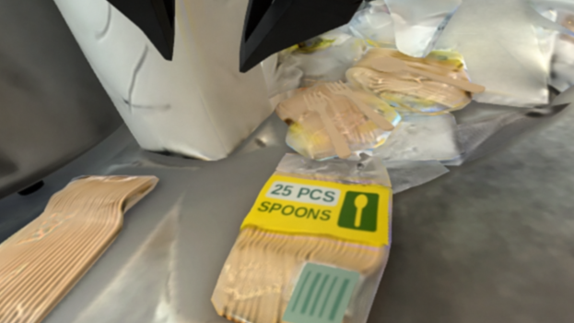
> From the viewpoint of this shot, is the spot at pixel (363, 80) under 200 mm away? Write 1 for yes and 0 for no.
0
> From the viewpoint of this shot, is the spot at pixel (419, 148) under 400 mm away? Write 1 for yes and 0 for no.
1
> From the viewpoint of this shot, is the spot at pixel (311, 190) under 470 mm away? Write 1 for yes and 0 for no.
1
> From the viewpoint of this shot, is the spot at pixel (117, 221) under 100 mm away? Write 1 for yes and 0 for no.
0
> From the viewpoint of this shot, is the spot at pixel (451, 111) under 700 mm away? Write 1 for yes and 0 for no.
1
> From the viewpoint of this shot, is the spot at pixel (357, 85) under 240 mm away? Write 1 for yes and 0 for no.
0
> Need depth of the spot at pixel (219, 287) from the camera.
180 mm
